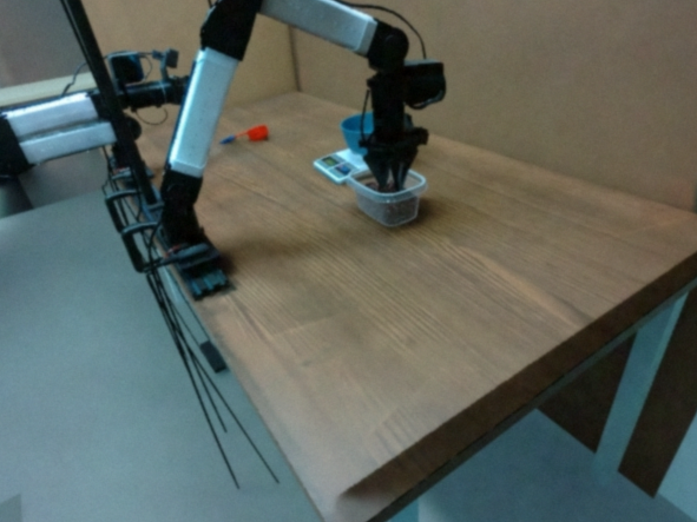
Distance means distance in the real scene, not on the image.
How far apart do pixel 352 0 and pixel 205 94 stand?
0.933 m

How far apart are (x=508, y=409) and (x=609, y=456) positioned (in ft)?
2.652

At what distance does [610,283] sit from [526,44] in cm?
57.5

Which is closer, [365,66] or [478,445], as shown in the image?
[478,445]

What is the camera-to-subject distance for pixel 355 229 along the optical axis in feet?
2.903

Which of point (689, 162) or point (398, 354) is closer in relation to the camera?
point (398, 354)

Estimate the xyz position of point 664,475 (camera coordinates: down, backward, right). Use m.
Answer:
(0.503, -1.075, 0.741)

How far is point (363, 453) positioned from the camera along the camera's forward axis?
479mm

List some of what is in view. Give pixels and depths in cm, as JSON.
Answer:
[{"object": "clear plastic container", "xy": [392, 211], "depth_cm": 85.3}]

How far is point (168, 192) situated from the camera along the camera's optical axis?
741 mm

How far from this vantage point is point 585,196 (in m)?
0.911

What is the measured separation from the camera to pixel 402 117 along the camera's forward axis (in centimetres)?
80.3

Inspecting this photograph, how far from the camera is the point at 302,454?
484mm

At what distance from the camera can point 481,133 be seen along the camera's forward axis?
116.8 centimetres

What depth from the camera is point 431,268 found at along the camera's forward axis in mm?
751

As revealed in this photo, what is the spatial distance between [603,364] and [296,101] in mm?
1376

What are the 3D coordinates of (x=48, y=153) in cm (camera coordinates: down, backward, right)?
(-24.9, -105.0, -69.5)

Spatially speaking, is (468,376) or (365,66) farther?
(365,66)
